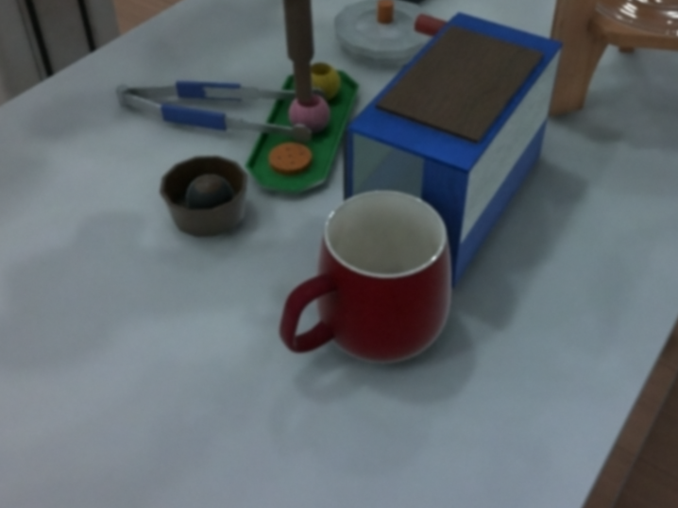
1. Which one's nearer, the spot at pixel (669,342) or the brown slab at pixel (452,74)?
brown slab at pixel (452,74)
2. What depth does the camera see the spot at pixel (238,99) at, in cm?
76.7
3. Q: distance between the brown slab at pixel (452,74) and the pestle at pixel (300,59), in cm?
11.3
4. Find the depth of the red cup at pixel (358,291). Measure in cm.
51.5
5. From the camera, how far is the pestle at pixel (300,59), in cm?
56.9
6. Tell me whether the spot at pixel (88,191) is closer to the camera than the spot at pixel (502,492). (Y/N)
N
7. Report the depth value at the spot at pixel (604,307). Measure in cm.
60.0
